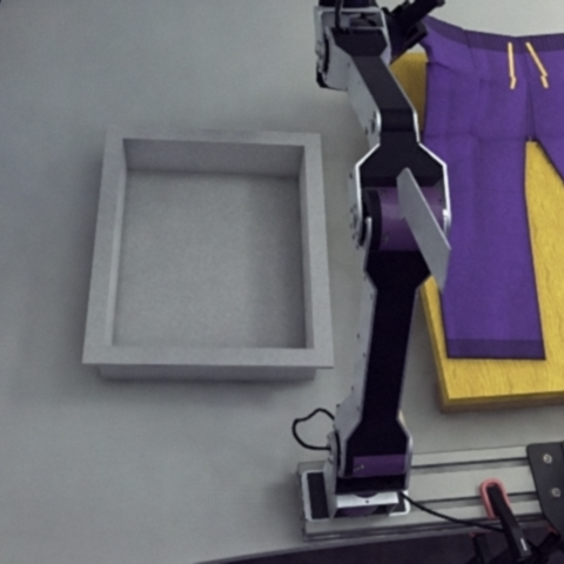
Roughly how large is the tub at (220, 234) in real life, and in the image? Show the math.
True size ~ 28.4 cm
Opposite edges: (94, 250), (327, 260)
Size in the image = sqrt((327 - 94)**2 + (260 - 250)**2) = 233 px
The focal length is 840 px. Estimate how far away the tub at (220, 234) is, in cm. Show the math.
Depth = focal length * true size / size in the image = 840 * 28.4 / 233 = 102.4 cm
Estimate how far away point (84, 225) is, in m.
1.120
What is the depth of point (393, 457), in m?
0.837
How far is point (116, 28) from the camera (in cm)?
130.5
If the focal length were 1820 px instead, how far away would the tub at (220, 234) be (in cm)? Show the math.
Depth = focal length * true size / size in the image = 1820 * 28.4 / 233 = 221.8 cm
